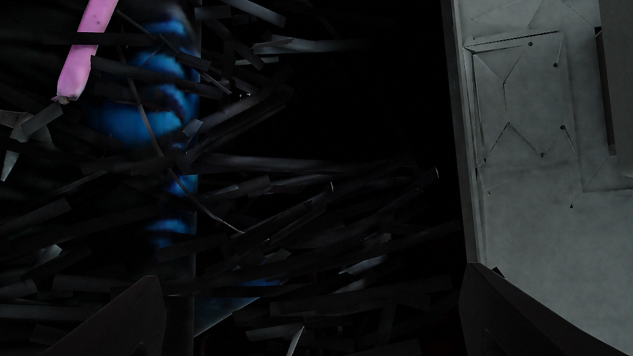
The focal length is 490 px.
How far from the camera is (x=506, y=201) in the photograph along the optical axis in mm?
481

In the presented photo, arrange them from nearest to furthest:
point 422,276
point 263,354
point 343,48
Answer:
point 343,48 < point 263,354 < point 422,276

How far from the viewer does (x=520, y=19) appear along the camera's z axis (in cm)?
48.3

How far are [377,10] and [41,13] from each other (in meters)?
0.565

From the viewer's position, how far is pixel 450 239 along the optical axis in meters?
0.732

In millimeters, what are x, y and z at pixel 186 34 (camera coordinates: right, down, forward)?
(-82, -91, 310)

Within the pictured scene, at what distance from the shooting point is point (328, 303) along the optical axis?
0.908 feet

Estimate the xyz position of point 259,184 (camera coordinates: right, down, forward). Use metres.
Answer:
(-0.036, 0.004, 0.303)

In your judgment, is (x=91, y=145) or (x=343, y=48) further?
(x=343, y=48)

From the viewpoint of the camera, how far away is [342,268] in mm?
730

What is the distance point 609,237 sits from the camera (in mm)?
458

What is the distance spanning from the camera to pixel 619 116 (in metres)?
0.385

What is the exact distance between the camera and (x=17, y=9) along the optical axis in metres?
0.296

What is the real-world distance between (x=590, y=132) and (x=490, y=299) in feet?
1.438

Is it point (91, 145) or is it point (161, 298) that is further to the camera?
point (91, 145)

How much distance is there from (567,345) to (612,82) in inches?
15.23

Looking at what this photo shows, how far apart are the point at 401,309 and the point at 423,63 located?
0.375 metres
